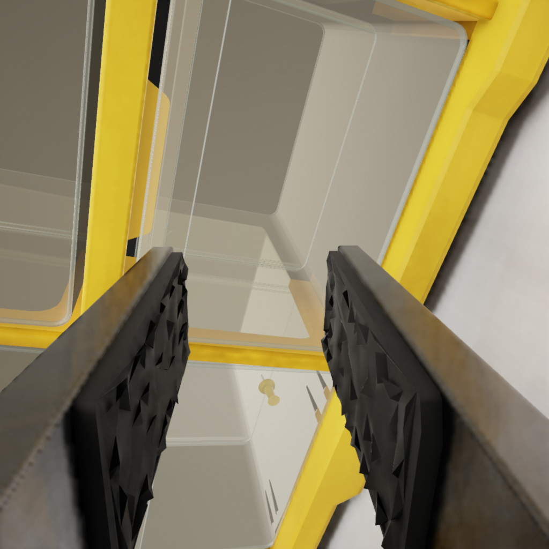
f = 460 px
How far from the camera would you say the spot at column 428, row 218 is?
The camera is 5.5in from the spot at column 428, row 218.

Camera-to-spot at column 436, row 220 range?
Roughly 5.6in.

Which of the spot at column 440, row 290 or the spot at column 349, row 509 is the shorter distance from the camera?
The spot at column 440, row 290 is nearer the lens.

